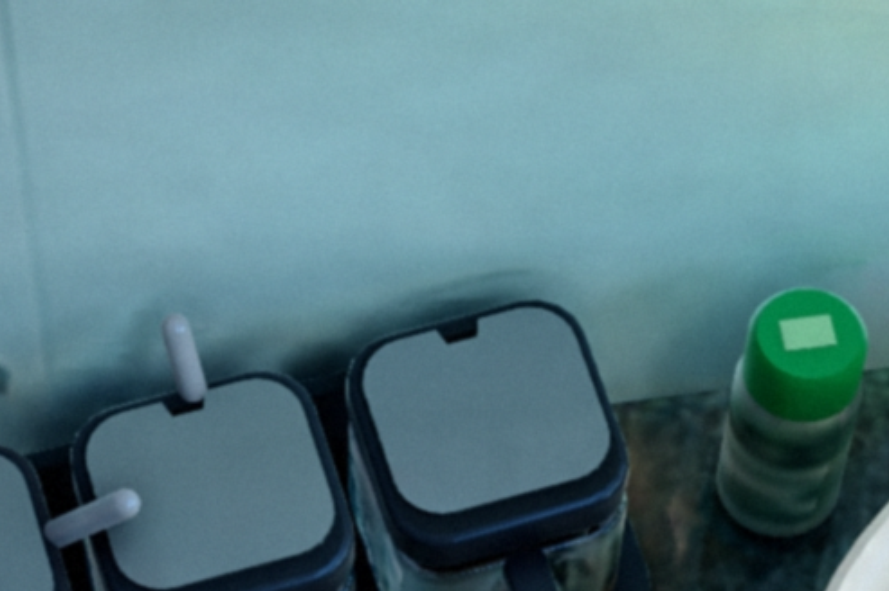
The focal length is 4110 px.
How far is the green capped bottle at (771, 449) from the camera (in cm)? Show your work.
Actual span ≈ 4.0 cm
Opposite edges: (723, 440), (845, 463)
Apparent span = sqrt((845 - 723)^2 + (463 - 440)^2) = 124 px
Depth = focal length * actual span / apparent span = 4110 * 4.0 / 124 = 132.6 cm
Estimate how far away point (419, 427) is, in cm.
126.7
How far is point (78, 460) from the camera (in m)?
1.262
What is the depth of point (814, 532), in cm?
136.6
